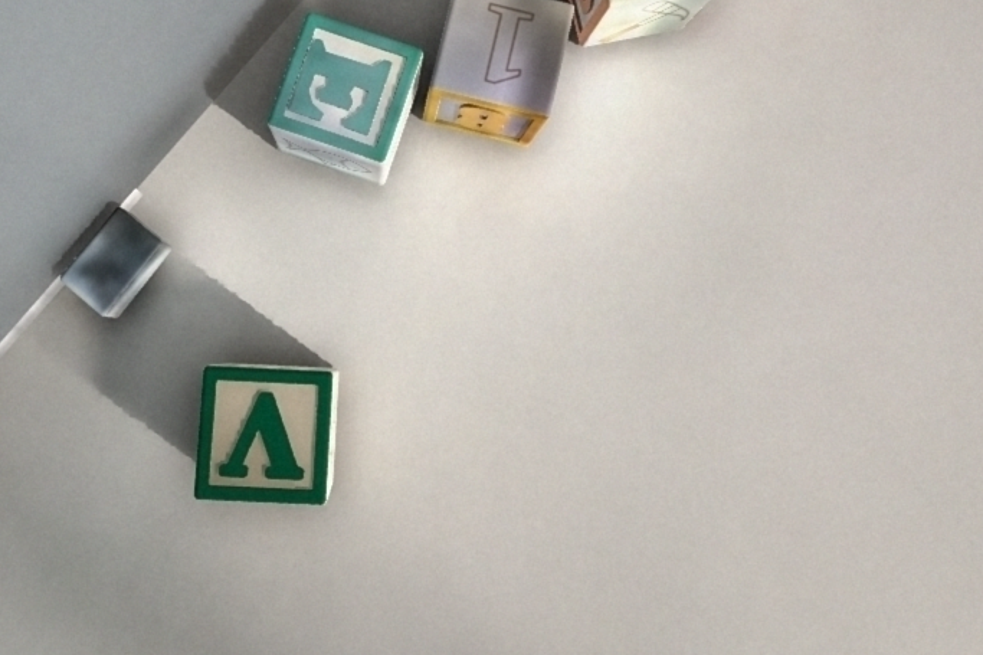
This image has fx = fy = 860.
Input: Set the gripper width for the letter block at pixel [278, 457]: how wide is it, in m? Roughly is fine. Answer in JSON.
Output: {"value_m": 0.03}
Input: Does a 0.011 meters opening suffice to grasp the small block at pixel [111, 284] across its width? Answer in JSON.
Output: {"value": false}
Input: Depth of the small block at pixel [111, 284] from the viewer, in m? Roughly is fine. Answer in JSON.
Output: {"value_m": 0.22}
